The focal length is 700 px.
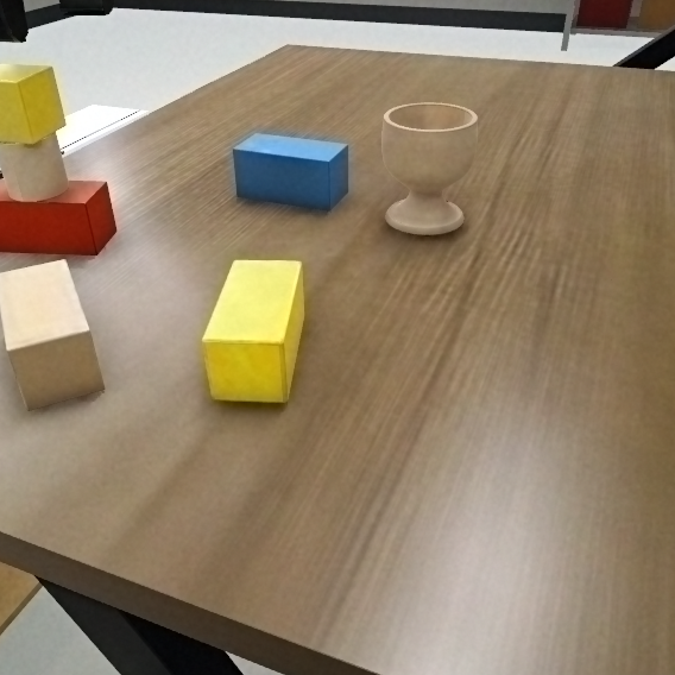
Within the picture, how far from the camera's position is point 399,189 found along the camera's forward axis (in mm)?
427

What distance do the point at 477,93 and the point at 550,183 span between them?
196 millimetres

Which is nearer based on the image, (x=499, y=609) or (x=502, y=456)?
(x=499, y=609)

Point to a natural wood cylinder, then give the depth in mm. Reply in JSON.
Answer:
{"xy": [40, 180], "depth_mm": 344}

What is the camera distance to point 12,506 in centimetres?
22.3

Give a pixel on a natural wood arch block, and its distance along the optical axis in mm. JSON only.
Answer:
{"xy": [25, 301], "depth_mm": 272}

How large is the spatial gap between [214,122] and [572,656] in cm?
46.3

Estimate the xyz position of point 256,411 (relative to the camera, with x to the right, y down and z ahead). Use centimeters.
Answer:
(-3.0, 2.7, 25.9)

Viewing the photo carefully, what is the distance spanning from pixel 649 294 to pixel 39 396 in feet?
0.87

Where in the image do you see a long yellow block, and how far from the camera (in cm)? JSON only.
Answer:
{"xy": [248, 329], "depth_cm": 25.4}

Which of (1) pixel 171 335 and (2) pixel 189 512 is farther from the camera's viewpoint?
(1) pixel 171 335

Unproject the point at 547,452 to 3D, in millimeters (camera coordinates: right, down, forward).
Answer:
(71, 39, 240)

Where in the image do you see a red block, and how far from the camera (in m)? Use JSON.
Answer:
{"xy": [90, 224], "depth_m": 0.353}

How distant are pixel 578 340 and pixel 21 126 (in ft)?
0.88

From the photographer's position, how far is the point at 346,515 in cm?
21.9

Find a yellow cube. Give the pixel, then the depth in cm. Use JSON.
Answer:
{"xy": [31, 94], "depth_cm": 32.3}

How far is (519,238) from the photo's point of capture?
1.217ft

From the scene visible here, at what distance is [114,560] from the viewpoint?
0.675 ft

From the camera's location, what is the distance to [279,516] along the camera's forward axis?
0.717 feet

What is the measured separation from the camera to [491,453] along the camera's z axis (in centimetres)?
24.0

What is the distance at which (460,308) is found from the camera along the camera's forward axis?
1.035ft

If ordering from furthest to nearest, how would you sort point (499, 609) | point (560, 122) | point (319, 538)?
1. point (560, 122)
2. point (319, 538)
3. point (499, 609)

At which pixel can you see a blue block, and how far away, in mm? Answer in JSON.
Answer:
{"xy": [320, 177], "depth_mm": 392}
